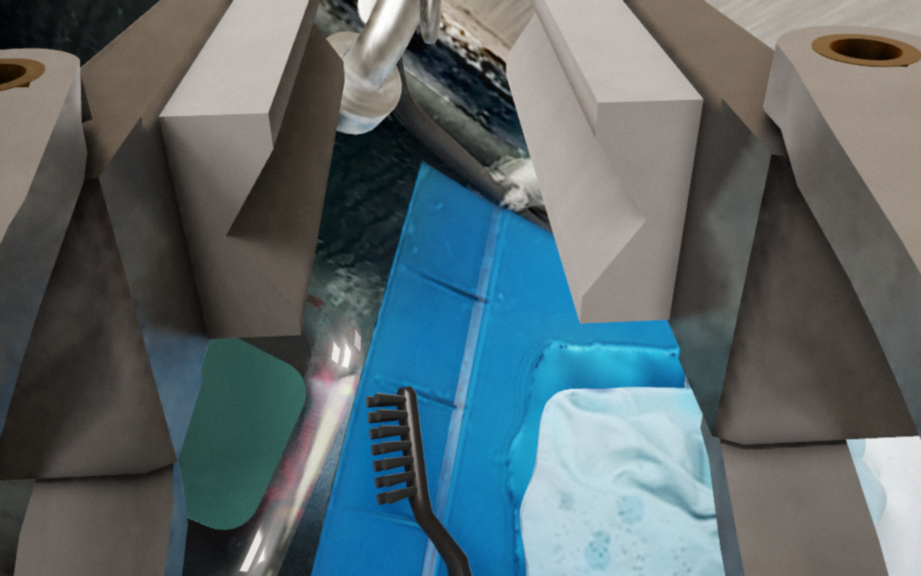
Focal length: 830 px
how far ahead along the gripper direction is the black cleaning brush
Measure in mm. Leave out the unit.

107

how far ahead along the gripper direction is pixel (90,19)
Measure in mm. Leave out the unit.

356

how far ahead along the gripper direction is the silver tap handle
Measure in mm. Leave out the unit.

39

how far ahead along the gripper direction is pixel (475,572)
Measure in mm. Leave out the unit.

88

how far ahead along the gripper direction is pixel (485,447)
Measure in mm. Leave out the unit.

125

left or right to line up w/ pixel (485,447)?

right

